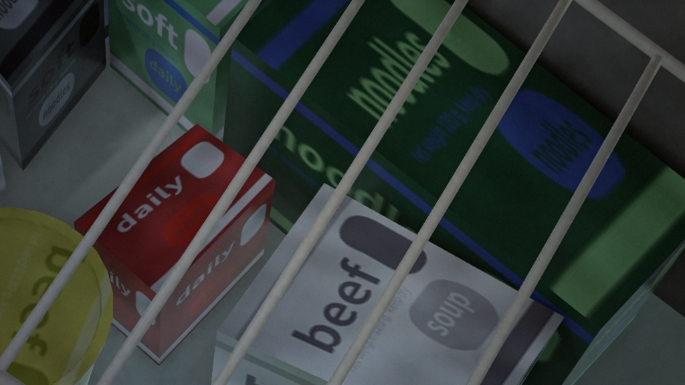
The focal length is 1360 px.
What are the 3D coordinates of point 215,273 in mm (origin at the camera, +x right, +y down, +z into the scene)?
(-74, 47, 792)

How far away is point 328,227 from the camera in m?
0.71

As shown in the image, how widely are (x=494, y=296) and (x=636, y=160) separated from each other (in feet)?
0.39

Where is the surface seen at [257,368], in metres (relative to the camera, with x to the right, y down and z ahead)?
(-0.043, 0.089, 0.685)

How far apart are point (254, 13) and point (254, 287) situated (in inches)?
7.86

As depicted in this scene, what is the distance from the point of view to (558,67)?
0.80 meters

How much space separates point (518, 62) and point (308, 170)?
0.447 ft

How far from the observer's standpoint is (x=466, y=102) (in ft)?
2.45

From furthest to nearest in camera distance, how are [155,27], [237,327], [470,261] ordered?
[155,27], [470,261], [237,327]

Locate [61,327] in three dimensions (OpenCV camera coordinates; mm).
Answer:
(-148, 71, 717)

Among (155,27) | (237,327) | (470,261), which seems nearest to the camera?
(237,327)

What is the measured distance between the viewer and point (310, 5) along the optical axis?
0.77 metres

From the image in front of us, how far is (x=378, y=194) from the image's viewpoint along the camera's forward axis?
0.75m

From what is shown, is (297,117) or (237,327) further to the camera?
(297,117)

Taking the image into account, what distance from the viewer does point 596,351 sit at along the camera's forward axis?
0.79 m

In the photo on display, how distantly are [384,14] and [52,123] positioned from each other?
0.24 meters

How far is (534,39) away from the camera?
0.79 metres

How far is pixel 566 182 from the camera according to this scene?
0.73m

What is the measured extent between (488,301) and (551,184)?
77mm

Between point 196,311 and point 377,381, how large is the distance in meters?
0.18

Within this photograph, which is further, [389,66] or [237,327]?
[389,66]

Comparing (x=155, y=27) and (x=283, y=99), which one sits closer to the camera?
(x=283, y=99)

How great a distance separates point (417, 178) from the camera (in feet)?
2.36
